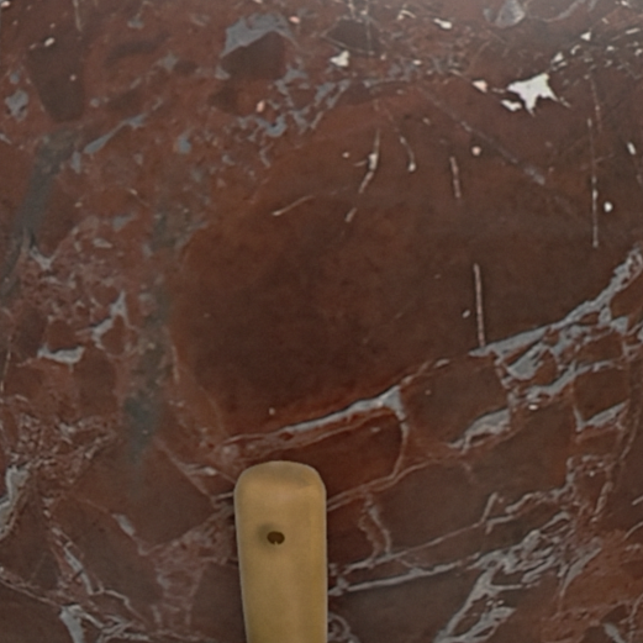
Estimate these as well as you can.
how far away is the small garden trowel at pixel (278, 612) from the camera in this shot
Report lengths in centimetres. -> 13.0
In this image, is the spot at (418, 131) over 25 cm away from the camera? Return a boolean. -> False
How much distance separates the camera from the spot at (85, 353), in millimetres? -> 152
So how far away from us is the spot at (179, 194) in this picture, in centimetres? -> 14.5
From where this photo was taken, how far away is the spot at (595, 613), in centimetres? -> 16.0
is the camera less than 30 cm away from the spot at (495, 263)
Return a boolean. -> True
